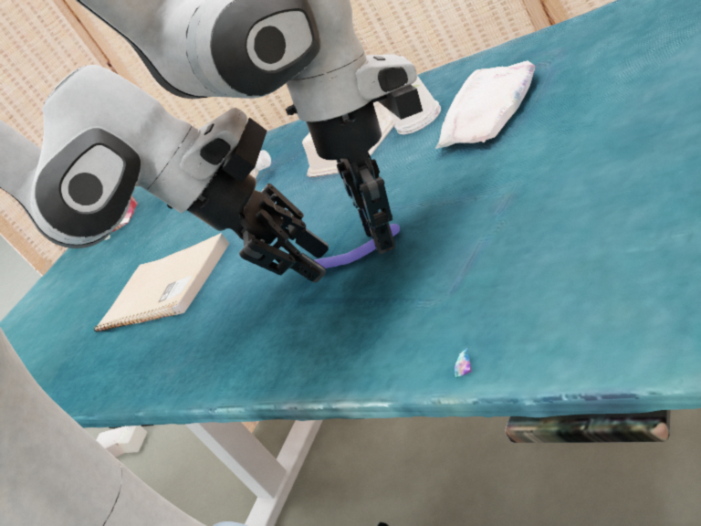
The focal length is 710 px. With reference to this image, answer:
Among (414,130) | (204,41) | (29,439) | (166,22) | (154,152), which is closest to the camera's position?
(29,439)

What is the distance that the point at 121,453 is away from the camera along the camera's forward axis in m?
2.259

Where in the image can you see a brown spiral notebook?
(154, 285)

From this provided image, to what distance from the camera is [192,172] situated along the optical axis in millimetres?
755

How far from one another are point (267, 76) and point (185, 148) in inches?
6.21

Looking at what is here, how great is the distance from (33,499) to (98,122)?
0.415 m

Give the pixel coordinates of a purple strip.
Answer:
(369, 248)

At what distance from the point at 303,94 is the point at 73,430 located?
40.1 cm

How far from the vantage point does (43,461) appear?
0.434 metres

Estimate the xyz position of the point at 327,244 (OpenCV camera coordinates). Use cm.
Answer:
(-2.9, -2.3, 88.1)

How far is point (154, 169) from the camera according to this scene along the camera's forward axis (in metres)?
0.752

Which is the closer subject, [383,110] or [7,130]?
[7,130]

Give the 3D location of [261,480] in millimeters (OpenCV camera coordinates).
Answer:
(-209, 511, 1672)

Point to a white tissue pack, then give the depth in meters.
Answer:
[484,120], 0.893 meters

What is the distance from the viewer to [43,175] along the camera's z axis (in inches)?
27.60

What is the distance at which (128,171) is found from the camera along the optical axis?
0.722m

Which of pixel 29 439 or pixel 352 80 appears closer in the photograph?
pixel 29 439

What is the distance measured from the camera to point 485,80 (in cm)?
94.3

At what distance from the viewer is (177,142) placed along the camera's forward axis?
753 millimetres

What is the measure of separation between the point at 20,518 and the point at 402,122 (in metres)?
0.764
